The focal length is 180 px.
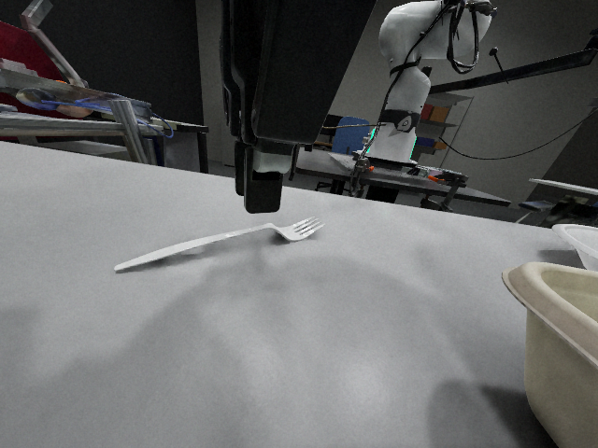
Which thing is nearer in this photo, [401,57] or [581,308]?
[581,308]

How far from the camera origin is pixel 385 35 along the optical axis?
51.3cm

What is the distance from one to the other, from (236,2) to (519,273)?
0.468 feet

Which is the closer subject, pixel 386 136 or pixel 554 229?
pixel 554 229

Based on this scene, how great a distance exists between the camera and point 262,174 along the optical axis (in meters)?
0.108

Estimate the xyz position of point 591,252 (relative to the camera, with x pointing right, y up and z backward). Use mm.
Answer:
(257, -25, -162)

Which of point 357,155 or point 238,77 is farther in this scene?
point 357,155

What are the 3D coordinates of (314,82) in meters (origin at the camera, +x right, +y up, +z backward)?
(0.005, 0.048, -0.062)

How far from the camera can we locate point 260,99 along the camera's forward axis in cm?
6.4

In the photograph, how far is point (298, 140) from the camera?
3.10 inches

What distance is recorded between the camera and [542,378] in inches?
2.39

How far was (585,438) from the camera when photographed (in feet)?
0.168

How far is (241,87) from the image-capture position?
3.29 inches

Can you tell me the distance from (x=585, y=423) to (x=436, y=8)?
2.466ft

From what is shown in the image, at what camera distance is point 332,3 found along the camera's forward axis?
1.90 inches

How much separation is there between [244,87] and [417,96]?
646 mm

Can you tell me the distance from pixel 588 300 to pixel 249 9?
175 mm
